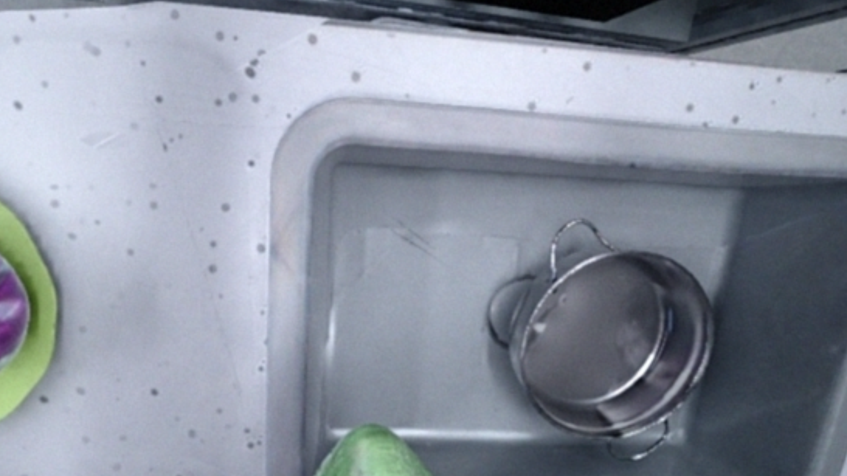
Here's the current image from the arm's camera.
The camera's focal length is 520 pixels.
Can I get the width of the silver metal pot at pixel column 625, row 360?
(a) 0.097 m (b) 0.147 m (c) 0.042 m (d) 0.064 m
a
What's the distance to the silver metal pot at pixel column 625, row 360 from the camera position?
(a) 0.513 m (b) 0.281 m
b
